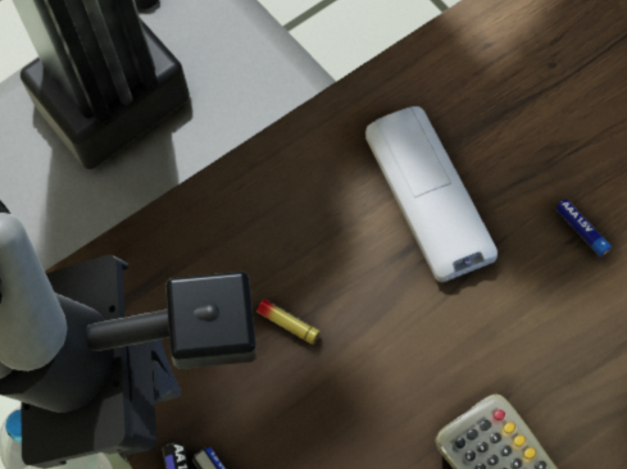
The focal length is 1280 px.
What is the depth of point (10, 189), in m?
1.544
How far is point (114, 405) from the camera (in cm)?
64.8
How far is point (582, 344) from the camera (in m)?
0.823
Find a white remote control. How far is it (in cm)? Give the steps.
Location: (441, 242)
Edge pixels: (400, 208), (460, 178)
Apparent span = sqrt((460 - 400)^2 + (208 - 178)^2) = 67 px
Actual span: about 4.5 cm
Distance from the camera = focal length * actual span / apparent span = 1280 * 4.5 / 67 = 86.0 cm
